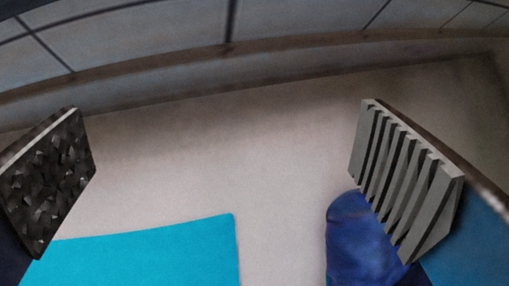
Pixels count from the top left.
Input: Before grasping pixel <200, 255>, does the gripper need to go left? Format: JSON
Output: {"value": true}
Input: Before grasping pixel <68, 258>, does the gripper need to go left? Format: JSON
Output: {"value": true}
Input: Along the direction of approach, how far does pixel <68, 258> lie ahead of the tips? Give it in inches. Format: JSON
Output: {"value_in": 3.1}
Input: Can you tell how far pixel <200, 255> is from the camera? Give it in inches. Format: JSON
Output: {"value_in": 9.2}
